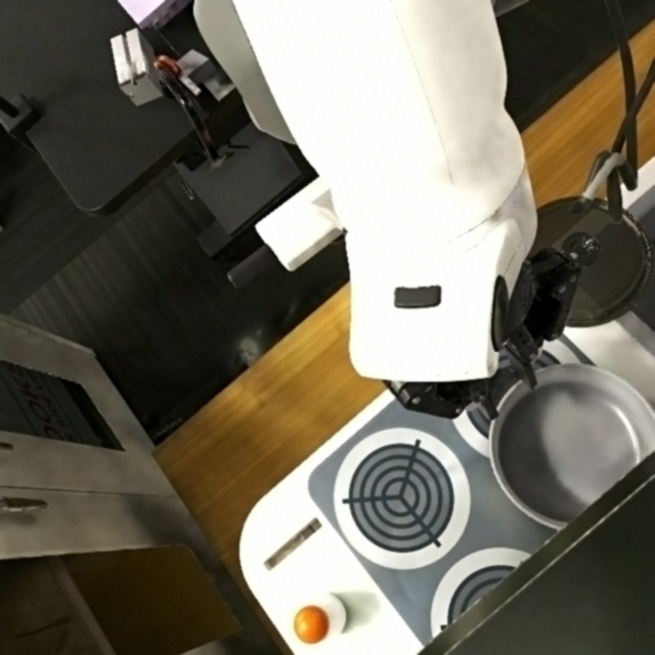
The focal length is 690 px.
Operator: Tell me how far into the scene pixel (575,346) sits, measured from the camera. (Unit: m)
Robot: 0.590
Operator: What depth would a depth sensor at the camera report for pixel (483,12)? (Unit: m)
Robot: 0.237
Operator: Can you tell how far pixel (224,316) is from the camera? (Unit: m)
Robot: 1.639
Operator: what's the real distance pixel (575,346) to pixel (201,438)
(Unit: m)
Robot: 0.772
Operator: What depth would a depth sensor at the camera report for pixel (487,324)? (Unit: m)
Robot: 0.289
